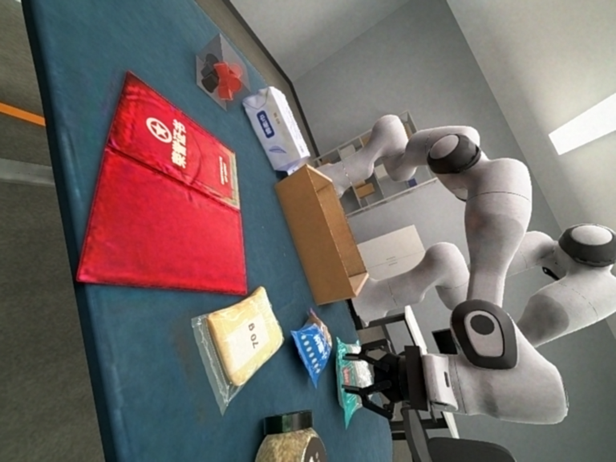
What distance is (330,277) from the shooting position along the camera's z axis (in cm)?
60.0

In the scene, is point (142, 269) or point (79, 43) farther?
point (79, 43)

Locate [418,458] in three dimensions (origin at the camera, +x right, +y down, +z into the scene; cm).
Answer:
(88.0, 181.5, 185.2)

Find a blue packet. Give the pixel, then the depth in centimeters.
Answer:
(313,346), 44.0 centimeters

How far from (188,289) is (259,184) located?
13.54 inches

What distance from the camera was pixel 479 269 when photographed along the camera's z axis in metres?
0.52

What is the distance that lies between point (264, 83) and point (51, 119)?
843 mm

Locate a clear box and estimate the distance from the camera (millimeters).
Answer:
[227,88], 519 millimeters

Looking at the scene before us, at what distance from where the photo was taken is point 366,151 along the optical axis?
86.7cm

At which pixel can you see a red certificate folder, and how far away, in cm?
(138,221), 27.1 cm

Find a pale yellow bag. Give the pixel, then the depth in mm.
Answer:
(236, 360), 292 mm

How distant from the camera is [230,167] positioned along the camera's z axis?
1.590 ft

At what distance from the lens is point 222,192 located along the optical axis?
0.43 meters

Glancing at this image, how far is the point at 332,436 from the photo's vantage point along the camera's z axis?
1.528 feet

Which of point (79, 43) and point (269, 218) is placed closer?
point (79, 43)

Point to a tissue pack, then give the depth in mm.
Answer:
(258, 107), 644 mm

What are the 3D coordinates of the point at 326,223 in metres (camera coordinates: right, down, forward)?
(0.046, -0.020, 0.597)

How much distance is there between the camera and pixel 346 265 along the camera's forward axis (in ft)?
2.74

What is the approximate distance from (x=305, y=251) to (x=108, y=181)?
438 mm

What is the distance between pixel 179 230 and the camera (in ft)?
1.04

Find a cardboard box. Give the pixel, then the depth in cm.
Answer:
[329, 255], 59.8 cm

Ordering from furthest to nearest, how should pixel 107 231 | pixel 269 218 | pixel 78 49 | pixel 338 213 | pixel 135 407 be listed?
1. pixel 338 213
2. pixel 269 218
3. pixel 78 49
4. pixel 107 231
5. pixel 135 407

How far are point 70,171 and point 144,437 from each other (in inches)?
10.52
